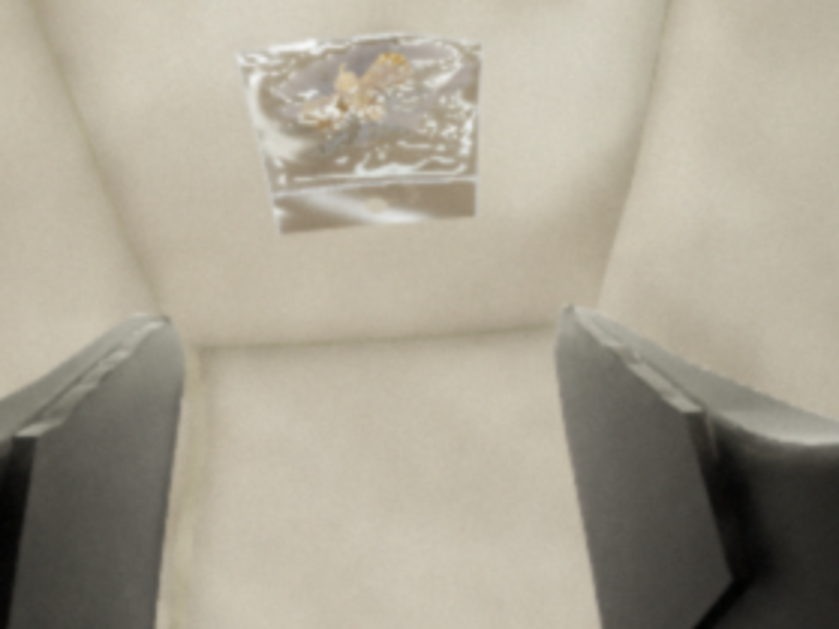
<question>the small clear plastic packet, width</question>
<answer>5.7 cm</answer>
